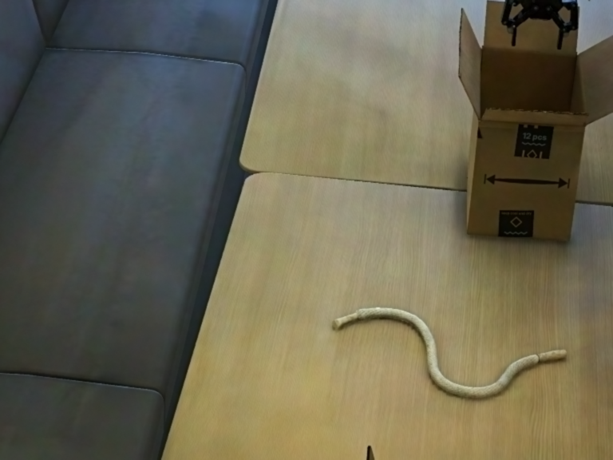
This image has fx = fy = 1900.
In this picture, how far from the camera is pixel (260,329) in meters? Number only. 3.51
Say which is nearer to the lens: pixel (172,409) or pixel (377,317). pixel (377,317)
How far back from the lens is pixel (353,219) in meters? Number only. 3.88
